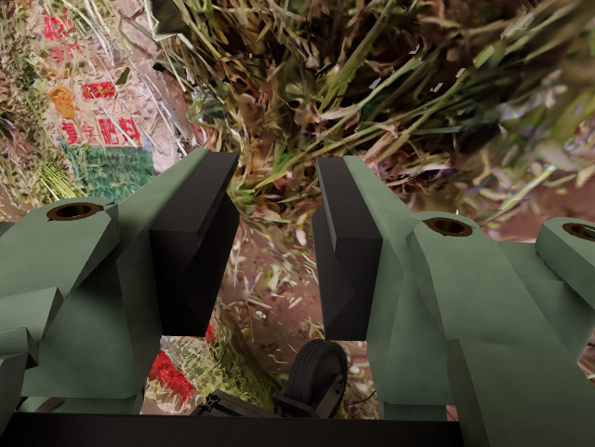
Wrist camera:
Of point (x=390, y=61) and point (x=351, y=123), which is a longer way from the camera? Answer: point (x=351, y=123)
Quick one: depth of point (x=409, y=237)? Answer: about 49 millimeters
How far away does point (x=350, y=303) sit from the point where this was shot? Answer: about 63 millimeters
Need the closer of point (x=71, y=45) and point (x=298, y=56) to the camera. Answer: point (x=298, y=56)
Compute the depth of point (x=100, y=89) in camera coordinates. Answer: about 802 millimeters
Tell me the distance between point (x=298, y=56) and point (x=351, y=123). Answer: about 93 millimeters
